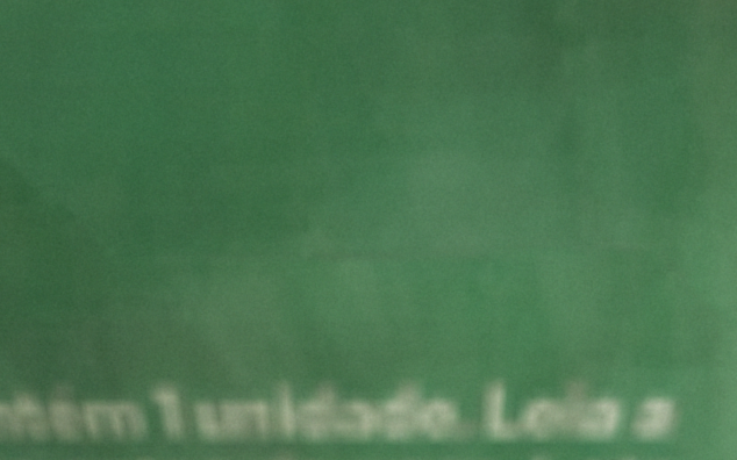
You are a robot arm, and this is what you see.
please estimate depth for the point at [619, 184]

1.3 inches.

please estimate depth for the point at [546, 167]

1.3 inches.

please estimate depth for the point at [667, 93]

1.2 inches.

